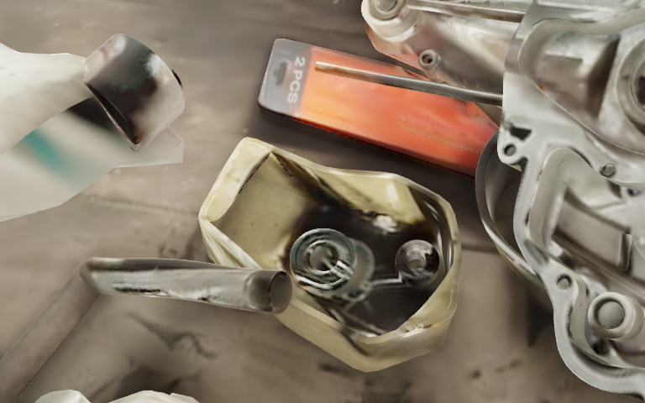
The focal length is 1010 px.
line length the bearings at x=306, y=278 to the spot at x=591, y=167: 21 centimeters
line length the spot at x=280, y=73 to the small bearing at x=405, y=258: 18 centimeters
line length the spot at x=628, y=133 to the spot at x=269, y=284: 22 centimeters
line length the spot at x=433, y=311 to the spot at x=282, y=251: 12 centimeters
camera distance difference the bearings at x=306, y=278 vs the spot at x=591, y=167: 11 centimeters
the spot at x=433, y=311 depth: 62 centimeters
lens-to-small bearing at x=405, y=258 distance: 68 centimeters
